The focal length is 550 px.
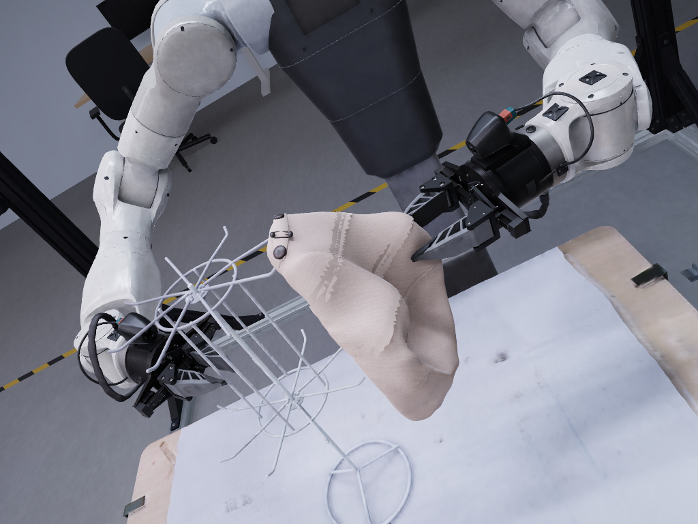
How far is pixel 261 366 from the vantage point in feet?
2.117

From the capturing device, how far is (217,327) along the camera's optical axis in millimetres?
731

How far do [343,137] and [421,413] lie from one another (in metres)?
0.513

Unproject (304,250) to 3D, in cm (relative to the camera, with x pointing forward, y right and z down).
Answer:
(48.5, -3.9, -1.0)

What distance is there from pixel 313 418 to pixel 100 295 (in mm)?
389

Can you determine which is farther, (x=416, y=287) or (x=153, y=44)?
(x=153, y=44)

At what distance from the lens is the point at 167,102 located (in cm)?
83.6

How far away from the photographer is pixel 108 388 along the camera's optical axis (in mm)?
678

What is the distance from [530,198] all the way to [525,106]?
0.095 m

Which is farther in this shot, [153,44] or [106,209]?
[106,209]

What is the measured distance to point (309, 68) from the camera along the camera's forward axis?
2.644 ft

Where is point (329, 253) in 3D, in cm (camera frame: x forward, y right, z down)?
(48.2, -1.7, -0.7)

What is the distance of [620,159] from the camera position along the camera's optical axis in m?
0.609

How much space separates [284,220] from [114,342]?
1.231ft

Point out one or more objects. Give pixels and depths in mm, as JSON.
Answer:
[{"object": "beige cloth hat", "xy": [420, 349], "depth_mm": 569}, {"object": "wire hook stand", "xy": [192, 296], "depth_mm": 579}]

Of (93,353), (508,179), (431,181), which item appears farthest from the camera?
(93,353)

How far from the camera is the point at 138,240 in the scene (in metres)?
0.880

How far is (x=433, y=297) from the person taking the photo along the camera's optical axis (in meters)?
0.603
